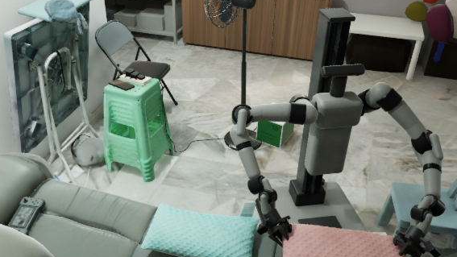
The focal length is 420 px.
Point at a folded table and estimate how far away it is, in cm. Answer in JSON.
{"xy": [45, 88], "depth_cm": 244.7}
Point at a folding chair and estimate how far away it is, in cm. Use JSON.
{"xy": [156, 72], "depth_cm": 322.6}
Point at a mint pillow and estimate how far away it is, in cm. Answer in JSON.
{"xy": [228, 244], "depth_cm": 161.0}
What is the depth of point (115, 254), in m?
1.684
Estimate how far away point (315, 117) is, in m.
1.677
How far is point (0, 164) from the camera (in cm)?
192.6
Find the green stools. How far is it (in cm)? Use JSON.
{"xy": [126, 110], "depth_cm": 253.9}
